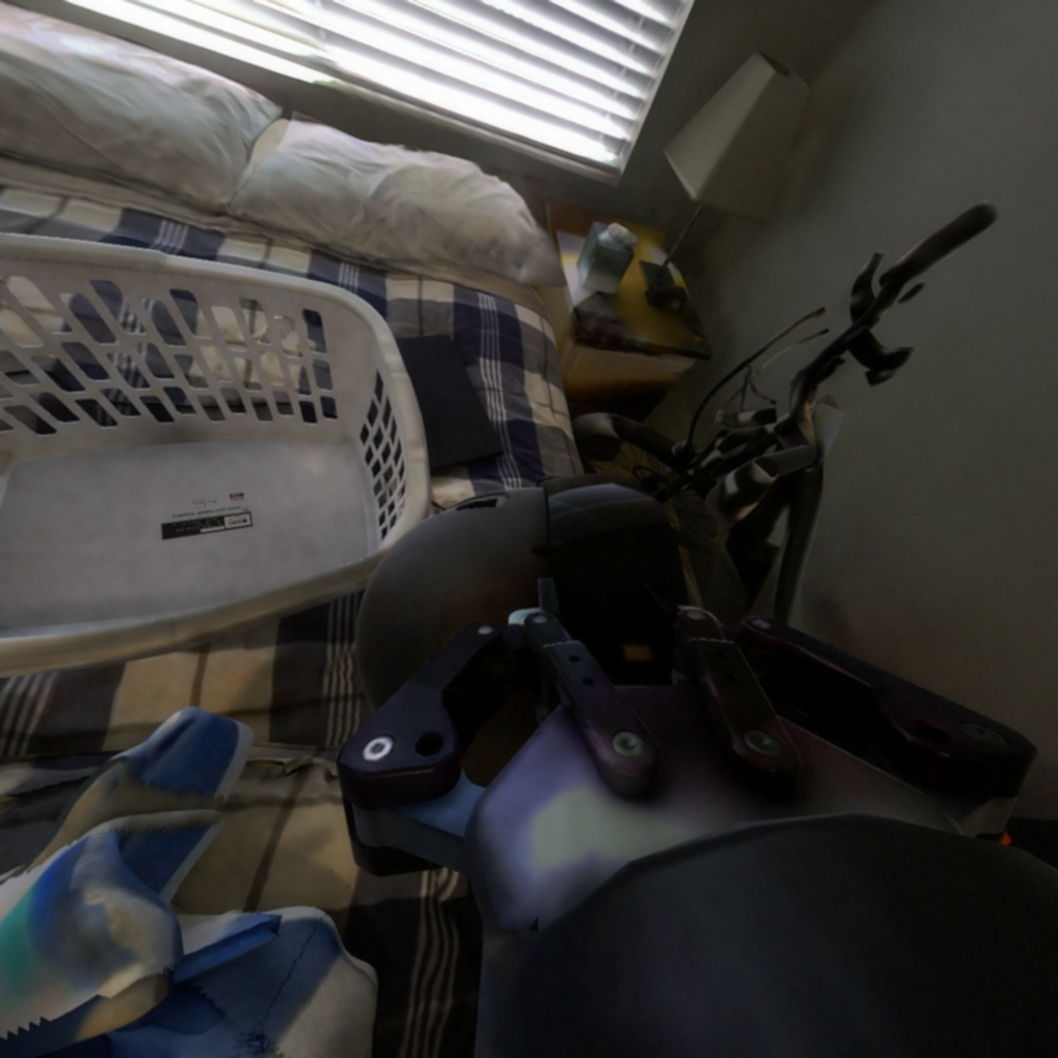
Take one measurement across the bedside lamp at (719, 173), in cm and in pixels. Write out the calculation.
Actual size ≈ 30.8 cm
Edges: (665, 155), (775, 192)
Size in the image = sqrt((775 - 665)^2 + (192 - 155)^2) = 116 px
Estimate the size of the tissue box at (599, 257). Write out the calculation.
Actual size ≈ 14.6 cm
Edges: (581, 250), (626, 268)
Size in the image = sqrt((626 - 581)^2 + (268 - 250)^2) = 48 px
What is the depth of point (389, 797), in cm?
6.7
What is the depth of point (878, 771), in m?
0.068
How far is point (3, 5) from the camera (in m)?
0.711
